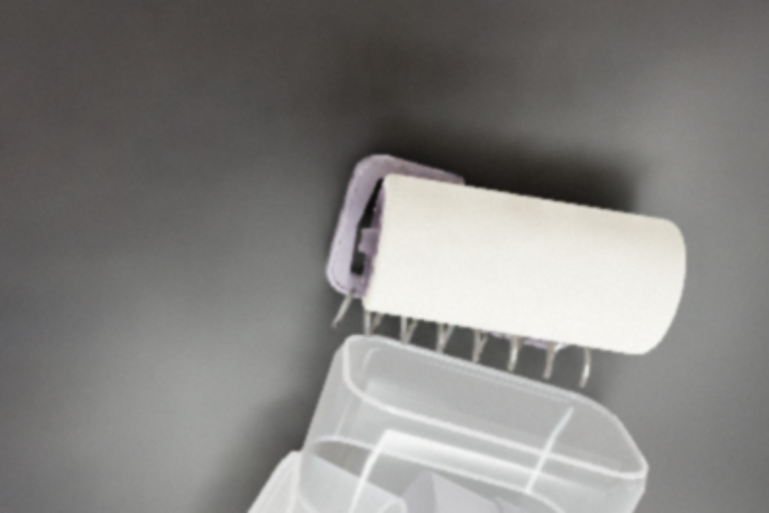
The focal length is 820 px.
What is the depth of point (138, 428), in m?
0.223
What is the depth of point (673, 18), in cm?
17.5
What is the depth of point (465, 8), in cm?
17.6
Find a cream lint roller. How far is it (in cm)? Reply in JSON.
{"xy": [492, 277], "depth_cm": 16.5}
